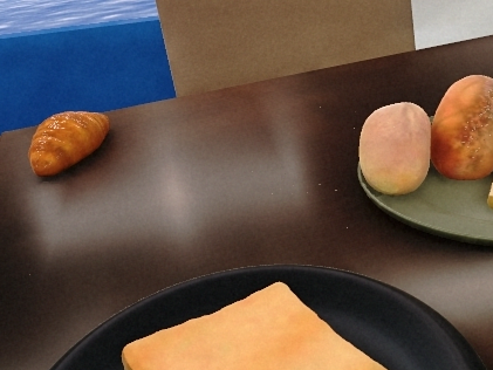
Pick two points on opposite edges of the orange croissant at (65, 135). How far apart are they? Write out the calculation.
Real size ≈ 6.3 cm
Edges: (52, 115), (81, 160)
Apparent size = sqrt((81 - 52)^2 + (160 - 115)^2) = 54 px
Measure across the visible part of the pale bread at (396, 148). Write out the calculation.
Real size ≈ 6.1 cm
Edges: (359, 148), (429, 148)
Apparent size = 429 - 359 = 70 px
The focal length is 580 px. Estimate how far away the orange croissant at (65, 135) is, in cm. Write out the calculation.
Distance from the camera = focal length * real size / apparent size = 580 * 6.3 / 54 = 67.7 cm
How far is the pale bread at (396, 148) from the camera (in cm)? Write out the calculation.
Distance from the camera = focal length * real size / apparent size = 580 * 6.1 / 70 = 50.5 cm
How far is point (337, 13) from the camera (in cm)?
122.1
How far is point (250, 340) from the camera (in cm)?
34.7
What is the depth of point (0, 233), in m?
0.540
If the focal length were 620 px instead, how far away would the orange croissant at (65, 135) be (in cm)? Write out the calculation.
Distance from the camera = focal length * real size / apparent size = 620 * 6.3 / 54 = 72.3 cm
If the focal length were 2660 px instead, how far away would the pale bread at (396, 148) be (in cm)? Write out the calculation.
Distance from the camera = focal length * real size / apparent size = 2660 * 6.1 / 70 = 231.8 cm
